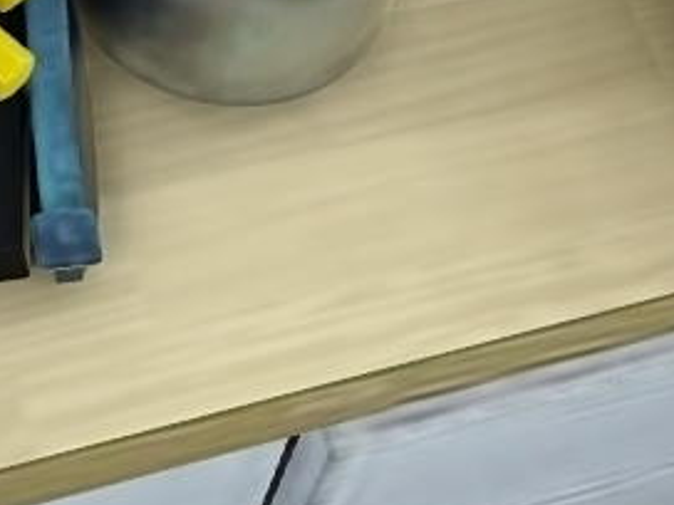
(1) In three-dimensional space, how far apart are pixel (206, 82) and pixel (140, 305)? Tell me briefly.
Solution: Roughly 0.068 meters.
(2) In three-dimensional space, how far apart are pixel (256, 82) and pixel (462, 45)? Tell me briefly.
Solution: Roughly 0.073 meters.
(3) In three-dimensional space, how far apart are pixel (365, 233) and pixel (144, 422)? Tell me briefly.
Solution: Roughly 0.085 meters.
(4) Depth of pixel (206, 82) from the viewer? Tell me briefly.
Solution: Roughly 0.494 meters from the viewpoint.
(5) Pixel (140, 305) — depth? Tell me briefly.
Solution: Around 0.473 meters.
